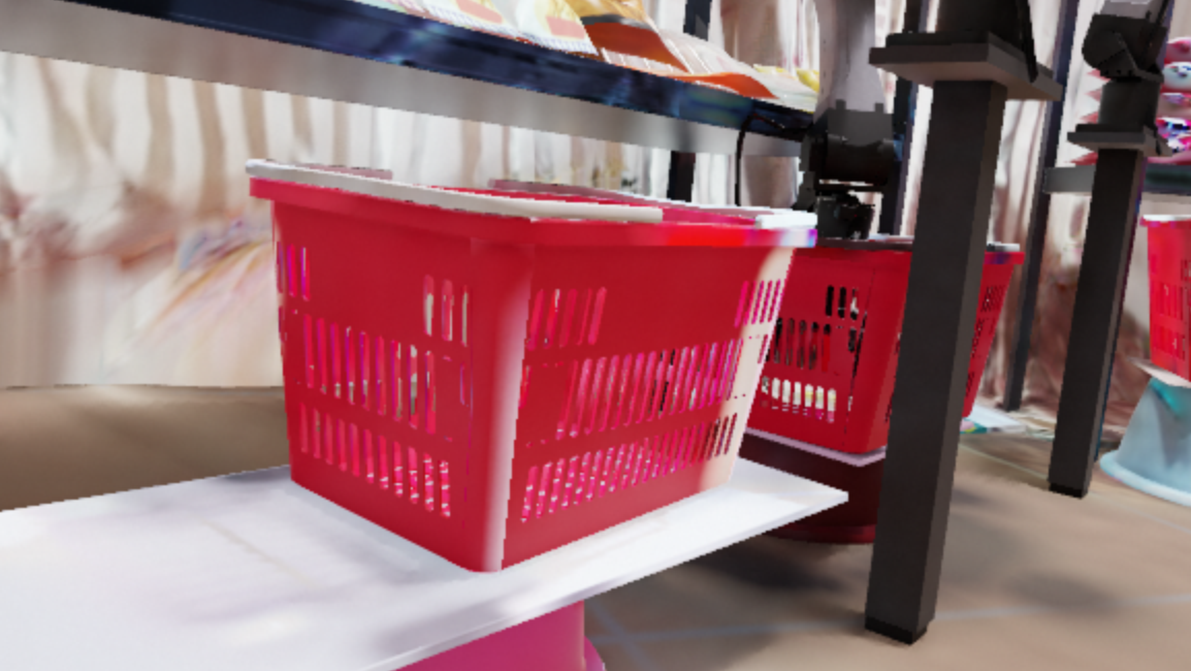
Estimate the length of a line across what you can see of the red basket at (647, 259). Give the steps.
Actual size ≈ 33.7 cm
Edge pixels: (280, 358), (753, 398)
Size in pixels = √((753 - 280)² + (398 - 358)²) = 475 px
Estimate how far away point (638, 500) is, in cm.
62.4
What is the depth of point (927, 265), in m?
0.747
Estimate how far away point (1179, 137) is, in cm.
139.4
